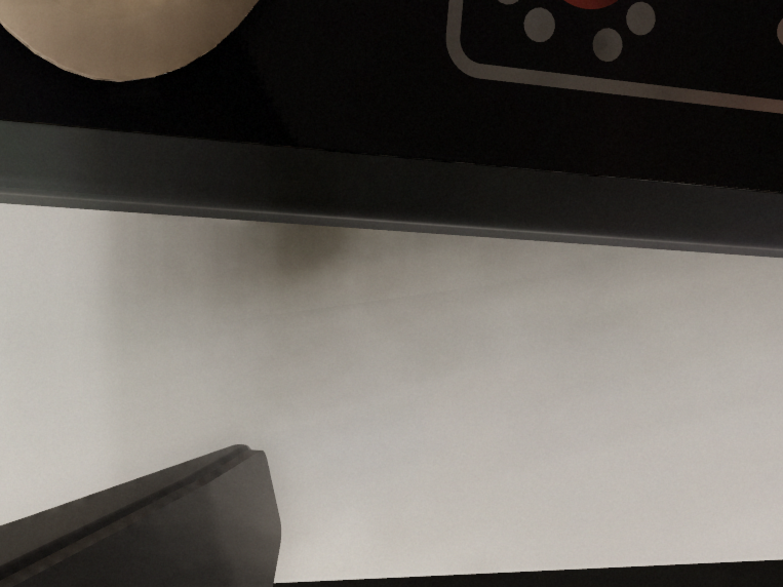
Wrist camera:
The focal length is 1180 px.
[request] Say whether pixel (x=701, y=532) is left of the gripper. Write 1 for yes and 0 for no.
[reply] 0
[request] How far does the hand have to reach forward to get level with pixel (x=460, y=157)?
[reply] Roughly 4.3 centimeters
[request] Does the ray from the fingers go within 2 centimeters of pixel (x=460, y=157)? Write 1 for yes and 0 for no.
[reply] 1
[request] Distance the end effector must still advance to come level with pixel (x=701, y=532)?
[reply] Roughly 3.0 centimeters
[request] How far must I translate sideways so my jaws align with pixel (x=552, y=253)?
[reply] 0.2 centimeters to the right
